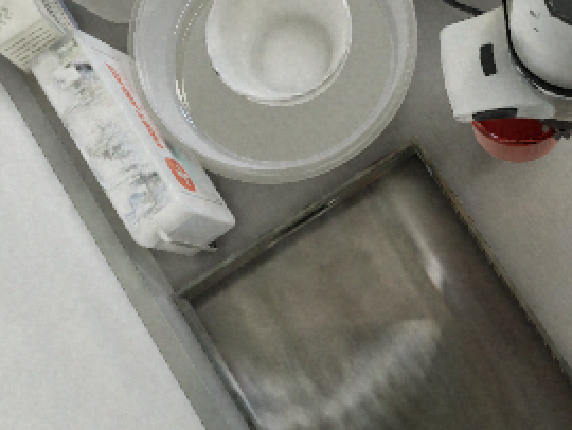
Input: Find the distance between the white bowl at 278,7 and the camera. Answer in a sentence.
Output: The white bowl at 278,7 sits 114.5 centimetres from the camera.
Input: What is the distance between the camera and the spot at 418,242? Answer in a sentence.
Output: The picture puts the spot at 418,242 at a depth of 111.4 centimetres.
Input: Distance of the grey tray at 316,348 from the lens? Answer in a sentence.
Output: The grey tray at 316,348 lies at roughly 111.4 centimetres from the camera.
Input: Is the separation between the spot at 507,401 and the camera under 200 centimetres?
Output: yes
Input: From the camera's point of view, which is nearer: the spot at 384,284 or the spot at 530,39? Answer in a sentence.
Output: Depth-wise, of the spot at 384,284 and the spot at 530,39, the nearer is the spot at 530,39.
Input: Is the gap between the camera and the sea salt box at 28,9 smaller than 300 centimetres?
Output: yes
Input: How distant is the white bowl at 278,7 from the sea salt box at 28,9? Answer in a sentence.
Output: The actual distance between the sea salt box at 28,9 and the white bowl at 278,7 is close to 23.0 centimetres.
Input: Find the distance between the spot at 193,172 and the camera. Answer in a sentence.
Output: From where the picture was taken, the spot at 193,172 is about 112.6 centimetres away.
